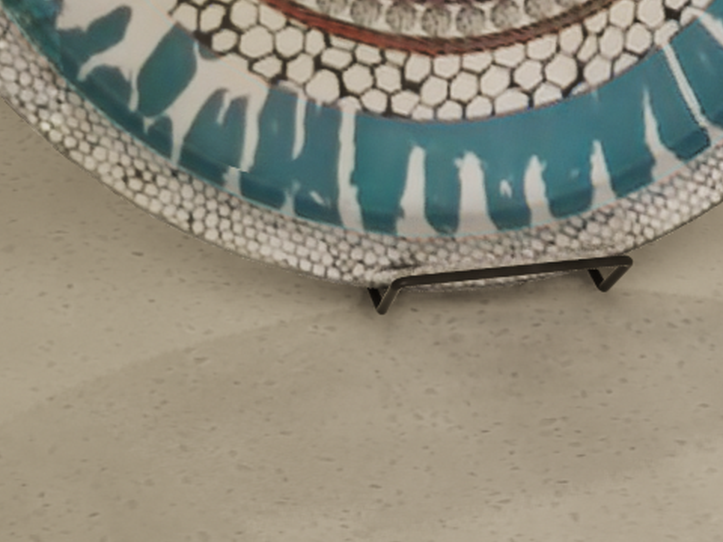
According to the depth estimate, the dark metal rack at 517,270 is 653mm from the camera.
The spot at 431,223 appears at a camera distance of 690mm.
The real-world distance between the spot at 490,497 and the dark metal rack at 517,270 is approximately 91mm.
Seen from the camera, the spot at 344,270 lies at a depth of 673mm.
